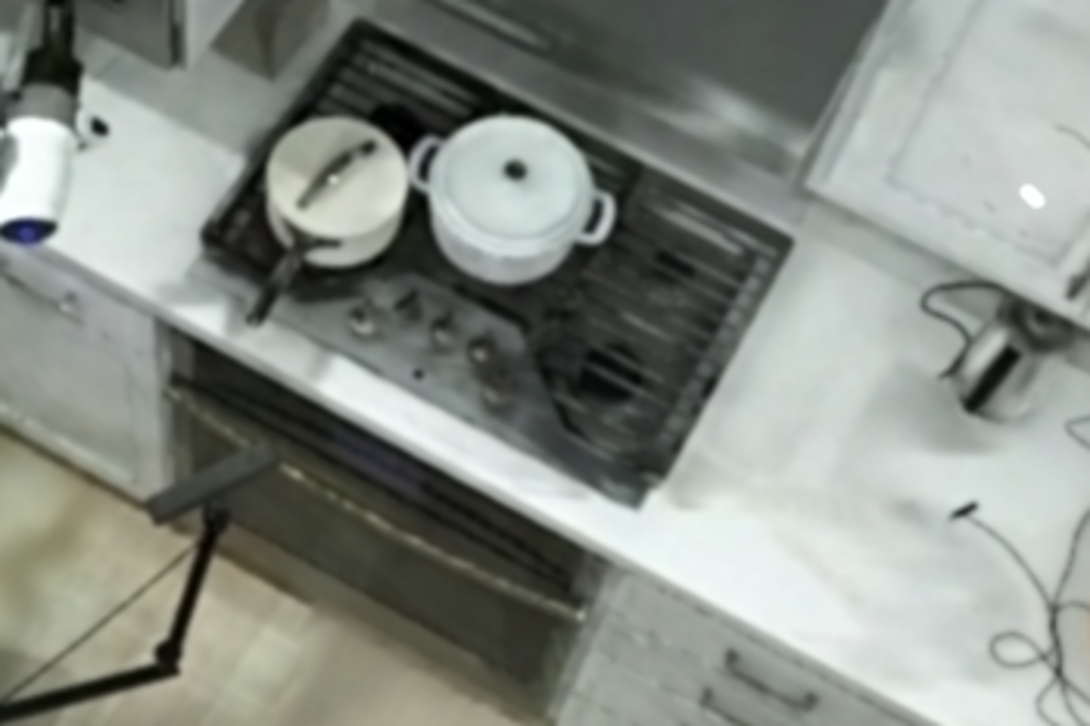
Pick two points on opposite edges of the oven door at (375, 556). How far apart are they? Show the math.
True size ≈ 75.4 cm
Opposite edges: (174, 448), (569, 660)
Apparent size = √((569 − 174)² + (660 − 448)²) = 448 px
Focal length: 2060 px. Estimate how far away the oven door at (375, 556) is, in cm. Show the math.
Distance from the camera = focal length × true size ÷ apparent size = 2060 × 75.4 ÷ 448 = 346.7 cm
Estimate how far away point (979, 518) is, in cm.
301.2
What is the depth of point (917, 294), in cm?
318.2
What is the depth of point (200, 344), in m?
3.13
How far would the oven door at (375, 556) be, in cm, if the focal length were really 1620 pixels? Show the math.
Distance from the camera = focal length × true size ÷ apparent size = 1620 × 75.4 ÷ 448 = 272.7 cm
